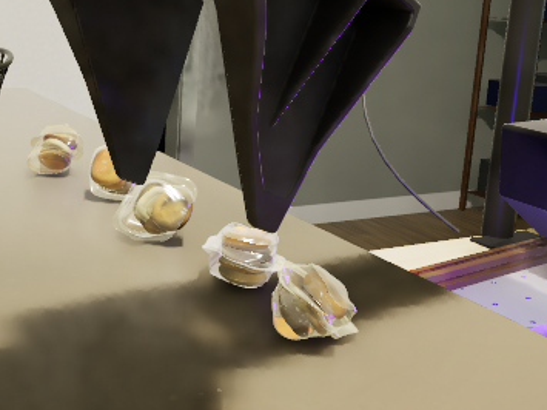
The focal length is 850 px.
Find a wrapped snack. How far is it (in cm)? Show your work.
Location: (313, 296)
Opposite edges: (271, 299), (347, 299)
Apparent size = 347 − 271 = 76 px
Physical size ≈ 3.3 cm
Distance from the camera = focal length × physical size / apparent size = 850 × 3.3 / 76 = 36.9 cm
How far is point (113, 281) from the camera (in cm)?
42.8
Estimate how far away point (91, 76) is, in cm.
27.6
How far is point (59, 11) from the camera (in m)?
0.272
